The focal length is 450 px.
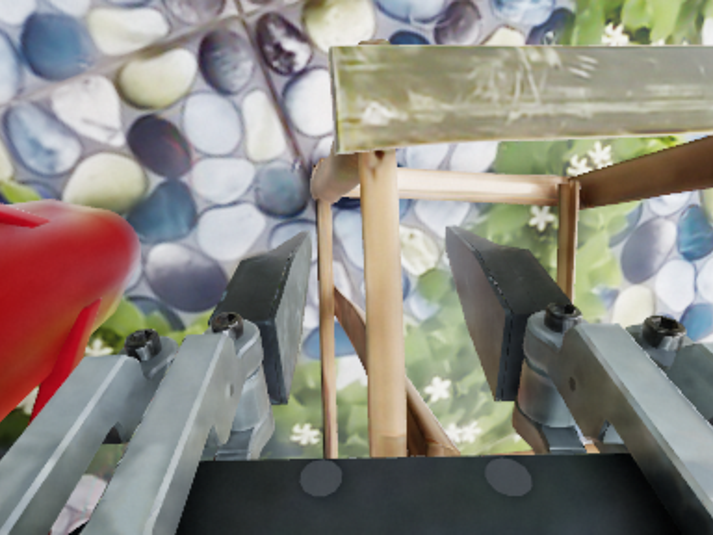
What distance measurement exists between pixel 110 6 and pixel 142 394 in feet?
1.029

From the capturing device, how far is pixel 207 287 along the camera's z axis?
0.329 metres

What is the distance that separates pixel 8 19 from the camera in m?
0.268

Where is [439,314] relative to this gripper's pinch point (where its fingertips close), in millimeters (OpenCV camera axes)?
(62, 49, 240)

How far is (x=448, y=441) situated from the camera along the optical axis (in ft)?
0.396

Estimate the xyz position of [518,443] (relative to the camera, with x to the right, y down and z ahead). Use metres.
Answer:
(0.149, 0.163, 0.422)

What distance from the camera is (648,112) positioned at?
0.402 ft

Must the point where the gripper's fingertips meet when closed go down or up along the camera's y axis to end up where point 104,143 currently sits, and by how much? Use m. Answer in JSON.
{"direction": "up", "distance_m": 0.074}

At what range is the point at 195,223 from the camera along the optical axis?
12.53 inches

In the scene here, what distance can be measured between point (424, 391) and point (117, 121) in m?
0.315

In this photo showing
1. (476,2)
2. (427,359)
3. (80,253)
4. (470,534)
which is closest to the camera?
(470,534)

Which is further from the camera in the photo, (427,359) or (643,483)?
(427,359)

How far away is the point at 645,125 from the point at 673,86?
0.49 inches

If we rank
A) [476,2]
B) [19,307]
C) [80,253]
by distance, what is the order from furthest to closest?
[476,2] > [80,253] > [19,307]

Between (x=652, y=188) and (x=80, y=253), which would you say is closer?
(x=80, y=253)

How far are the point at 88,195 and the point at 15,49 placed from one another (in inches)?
3.86

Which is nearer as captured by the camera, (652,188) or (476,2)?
(652,188)

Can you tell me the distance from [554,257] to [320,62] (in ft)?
0.817

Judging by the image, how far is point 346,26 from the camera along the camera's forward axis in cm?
31.5

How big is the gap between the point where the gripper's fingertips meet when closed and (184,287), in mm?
232

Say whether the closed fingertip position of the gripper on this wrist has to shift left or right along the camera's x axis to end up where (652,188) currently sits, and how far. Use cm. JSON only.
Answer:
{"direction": "right", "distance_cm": 18.1}

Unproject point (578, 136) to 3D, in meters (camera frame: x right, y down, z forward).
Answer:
(0.058, -0.034, 0.121)

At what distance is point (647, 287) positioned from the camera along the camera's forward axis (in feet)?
1.373

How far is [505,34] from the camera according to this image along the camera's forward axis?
34.2 cm

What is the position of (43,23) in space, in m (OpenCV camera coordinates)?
(-0.199, -0.155, 0.273)

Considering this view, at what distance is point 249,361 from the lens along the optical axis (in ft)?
0.237
